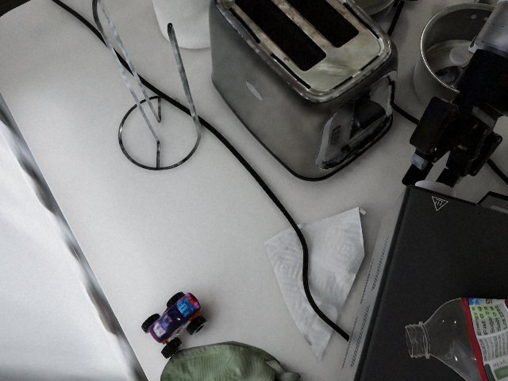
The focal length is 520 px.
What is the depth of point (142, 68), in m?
0.812
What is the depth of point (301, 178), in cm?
70.4
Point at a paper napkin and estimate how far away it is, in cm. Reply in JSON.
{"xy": [338, 267], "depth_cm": 67.2}
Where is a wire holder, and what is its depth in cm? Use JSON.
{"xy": [173, 40], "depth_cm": 55.7}
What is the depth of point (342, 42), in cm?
64.7
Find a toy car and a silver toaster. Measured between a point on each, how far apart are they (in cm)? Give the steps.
Toy car: pixel (175, 314), depth ≈ 62.2 cm
Silver toaster: pixel (330, 59), depth ≈ 58.6 cm
Offset in the image plane ≈ 34.8 cm
Depth offset = 62.2 - 58.6 = 3.6 cm
Total distance = √(offset in the image plane² + depth offset²) = √(34.8² + 3.6²) = 35.0 cm
